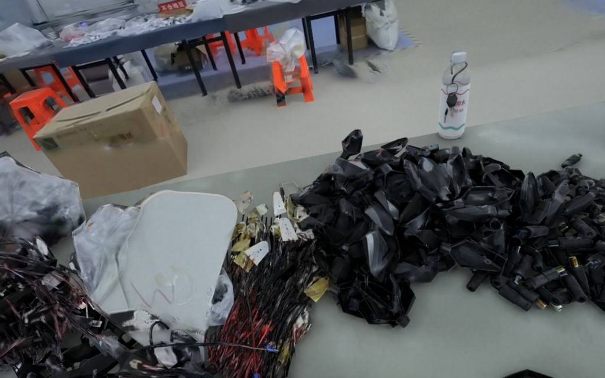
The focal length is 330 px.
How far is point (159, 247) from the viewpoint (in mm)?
611

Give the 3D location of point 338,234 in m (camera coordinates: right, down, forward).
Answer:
(0.066, 0.082, 0.592)

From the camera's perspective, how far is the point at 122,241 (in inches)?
25.02

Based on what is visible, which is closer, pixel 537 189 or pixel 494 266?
pixel 494 266

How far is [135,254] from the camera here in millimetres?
618

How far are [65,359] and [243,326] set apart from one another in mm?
304

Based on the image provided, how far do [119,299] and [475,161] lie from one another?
693mm

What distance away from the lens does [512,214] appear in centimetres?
60.5

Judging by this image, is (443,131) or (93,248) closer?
(93,248)

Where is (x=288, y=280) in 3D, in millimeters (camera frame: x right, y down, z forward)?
(-26, 162, 580)

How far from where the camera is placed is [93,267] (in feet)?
1.925

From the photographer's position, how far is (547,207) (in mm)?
529

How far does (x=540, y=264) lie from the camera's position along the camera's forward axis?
1.701 feet

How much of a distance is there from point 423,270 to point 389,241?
75mm

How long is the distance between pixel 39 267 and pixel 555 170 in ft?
3.167

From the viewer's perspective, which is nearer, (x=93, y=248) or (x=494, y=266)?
(x=494, y=266)

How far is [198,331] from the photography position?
0.497 meters
